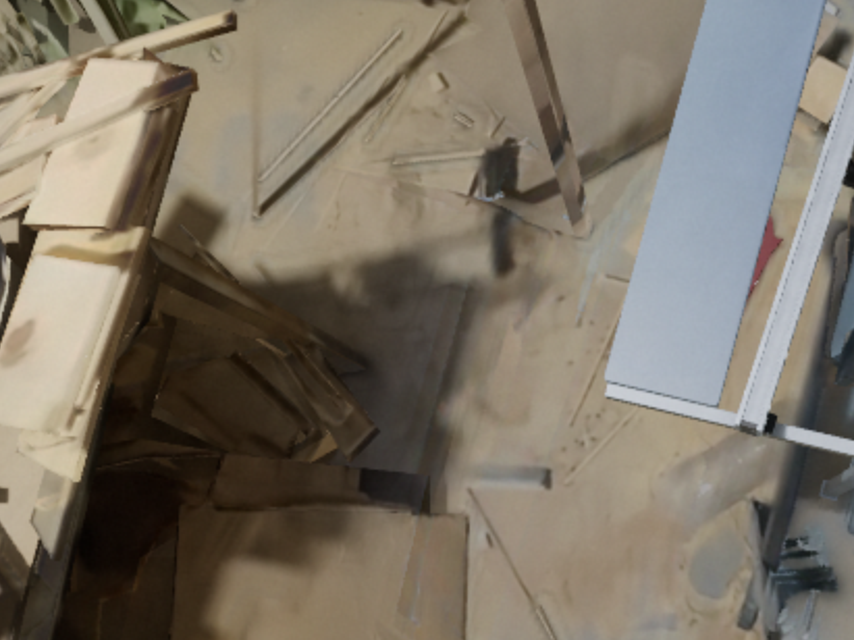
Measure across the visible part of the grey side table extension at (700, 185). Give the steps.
Physical size: about 13.3 cm
Edges: (659, 174), (772, 204)
Size in the image = sqrt((772 - 659)^2 + (204 - 174)^2) = 117 px
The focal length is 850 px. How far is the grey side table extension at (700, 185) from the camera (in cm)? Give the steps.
Distance from the camera = focal length * physical size / size in the image = 850 * 13.3 / 117 = 96.6 cm
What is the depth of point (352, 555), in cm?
168.3
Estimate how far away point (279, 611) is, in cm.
156.3
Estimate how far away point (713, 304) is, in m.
0.96
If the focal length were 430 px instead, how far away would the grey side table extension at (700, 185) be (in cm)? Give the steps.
Distance from the camera = focal length * physical size / size in the image = 430 * 13.3 / 117 = 48.9 cm
